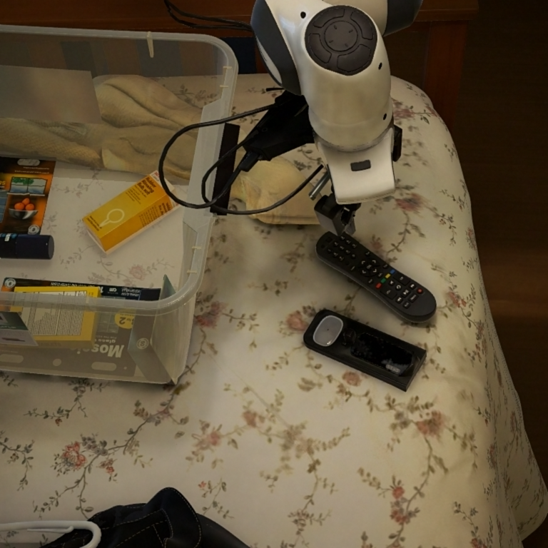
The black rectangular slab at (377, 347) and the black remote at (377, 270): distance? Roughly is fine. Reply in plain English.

About 0.1 meters, straight-line.

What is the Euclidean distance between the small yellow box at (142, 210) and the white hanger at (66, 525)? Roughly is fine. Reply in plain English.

About 0.5 meters.

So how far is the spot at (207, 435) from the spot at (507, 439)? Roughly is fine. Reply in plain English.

0.5 meters

